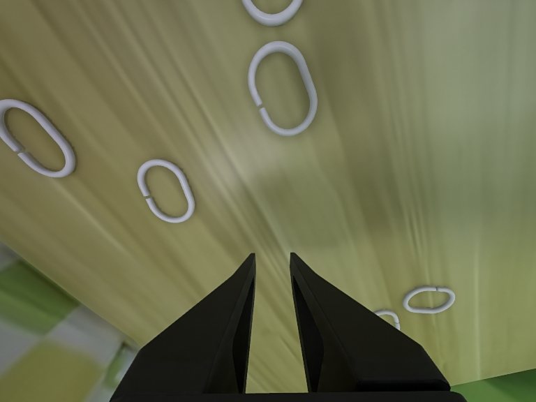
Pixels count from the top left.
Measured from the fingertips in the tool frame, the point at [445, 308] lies 7.8 inches right, 4.0 inches down and 1.4 inches forward.
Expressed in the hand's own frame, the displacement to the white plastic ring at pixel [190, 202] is 2.7 inches left, 1.2 inches up and 1.4 inches forward.
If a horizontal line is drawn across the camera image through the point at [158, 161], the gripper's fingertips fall below it.
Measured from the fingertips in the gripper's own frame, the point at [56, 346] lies 8.4 inches left, 4.5 inches down and 0.3 inches forward.
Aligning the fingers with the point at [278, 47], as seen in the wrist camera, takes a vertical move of 5.1 inches up.
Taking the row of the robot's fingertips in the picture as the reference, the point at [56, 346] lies below it.
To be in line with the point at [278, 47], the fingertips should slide 0.1 inches right.
